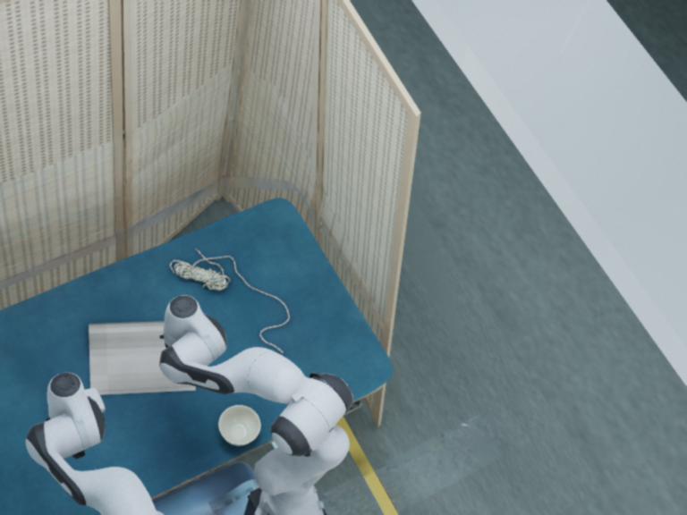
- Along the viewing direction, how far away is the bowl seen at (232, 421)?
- roughly 3.61 meters
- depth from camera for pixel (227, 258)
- roughly 3.88 meters
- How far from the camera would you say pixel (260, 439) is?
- roughly 3.61 meters
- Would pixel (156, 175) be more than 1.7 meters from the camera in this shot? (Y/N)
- Y
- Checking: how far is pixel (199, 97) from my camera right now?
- roughly 4.05 meters
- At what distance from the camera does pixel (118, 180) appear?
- roughly 3.98 meters
